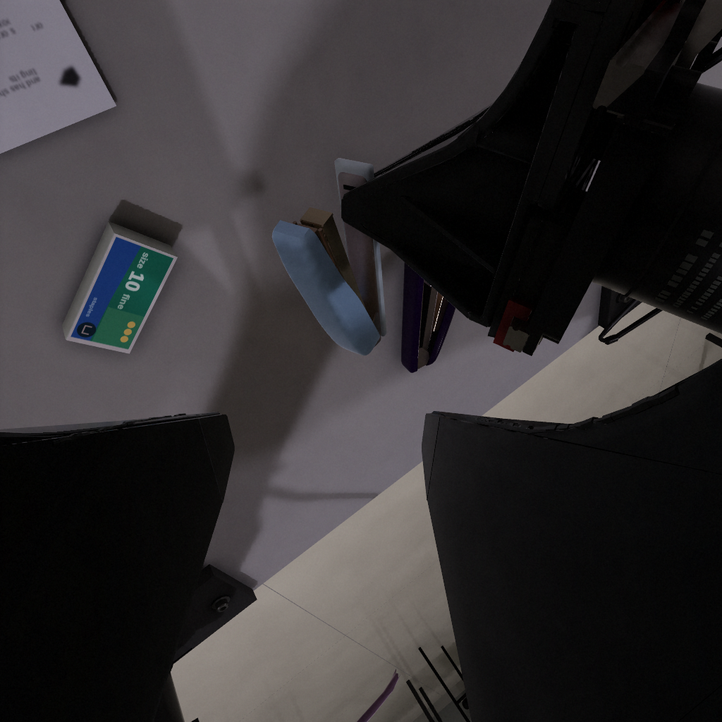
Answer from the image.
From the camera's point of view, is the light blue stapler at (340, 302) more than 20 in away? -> no
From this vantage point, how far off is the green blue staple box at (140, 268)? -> 213 mm
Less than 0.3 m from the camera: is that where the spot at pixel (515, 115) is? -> yes
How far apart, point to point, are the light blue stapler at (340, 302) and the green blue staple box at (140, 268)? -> 87 mm
